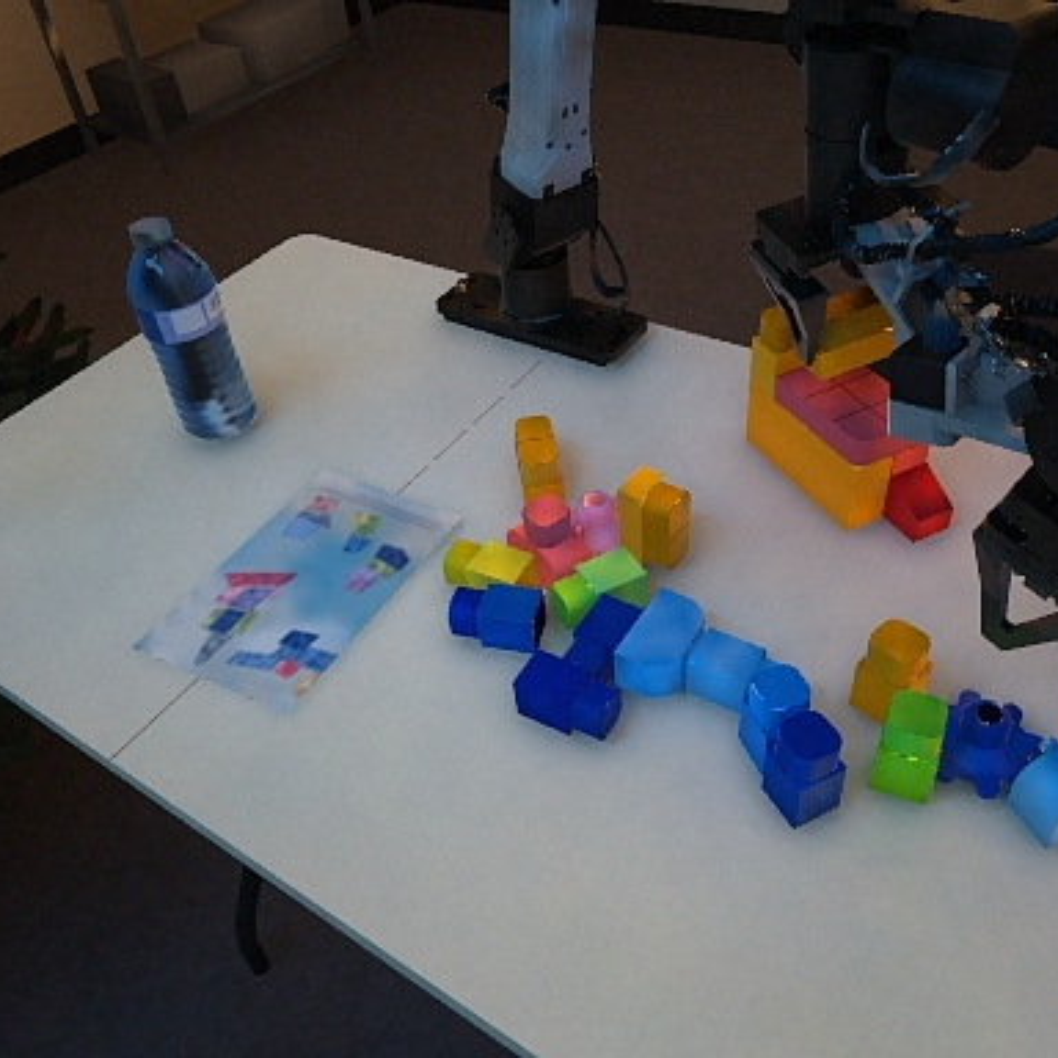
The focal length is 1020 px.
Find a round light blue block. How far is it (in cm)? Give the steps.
Location: (662, 640)
Endpoints: (639, 693), (679, 595)
Size in the image = sqrt((679 - 639)^2 + (693 - 595)^2) = 106 px
Real size ≈ 6.8 cm
Depth = focal length * real size / size in the image = 1020 * 6.8 / 106 = 65.4 cm
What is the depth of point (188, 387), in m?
0.83
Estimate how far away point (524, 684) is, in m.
0.61
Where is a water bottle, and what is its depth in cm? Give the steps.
Location: (174, 320)
Endpoints: (157, 245), (222, 437)
Size in the image = sqrt((222 - 157)^2 + (437 - 245)^2) = 203 px
Real size ≈ 16.7 cm
Depth = focal length * real size / size in the image = 1020 * 16.7 / 203 = 83.9 cm
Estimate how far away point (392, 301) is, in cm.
101.9
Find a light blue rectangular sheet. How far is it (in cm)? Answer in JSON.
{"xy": [265, 640], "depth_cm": 69.5}
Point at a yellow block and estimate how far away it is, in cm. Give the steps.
Location: (497, 568)
Endpoints: (444, 564), (537, 564)
Size in the image = 537 - 444 = 93 px
Real size ≈ 6.4 cm
Depth = focal length * real size / size in the image = 1020 * 6.4 / 93 = 70.2 cm
